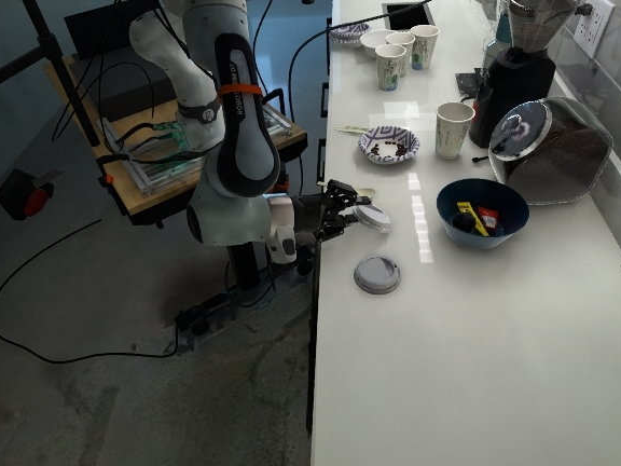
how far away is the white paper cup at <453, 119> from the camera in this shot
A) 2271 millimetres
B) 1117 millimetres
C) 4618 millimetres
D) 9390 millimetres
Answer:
B)
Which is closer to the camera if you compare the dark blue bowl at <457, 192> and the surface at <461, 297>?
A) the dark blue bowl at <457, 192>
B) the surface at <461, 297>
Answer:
B)
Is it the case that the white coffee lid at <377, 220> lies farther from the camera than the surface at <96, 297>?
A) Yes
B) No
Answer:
B)
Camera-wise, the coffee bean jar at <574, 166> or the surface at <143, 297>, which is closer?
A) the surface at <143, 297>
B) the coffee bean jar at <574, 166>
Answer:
B)
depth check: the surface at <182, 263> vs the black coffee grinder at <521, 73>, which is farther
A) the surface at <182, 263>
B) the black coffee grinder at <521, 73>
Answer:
A)
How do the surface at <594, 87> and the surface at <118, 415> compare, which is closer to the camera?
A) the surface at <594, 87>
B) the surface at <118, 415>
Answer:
A)
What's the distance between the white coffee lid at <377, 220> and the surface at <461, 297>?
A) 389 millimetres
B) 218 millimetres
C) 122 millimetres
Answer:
B)
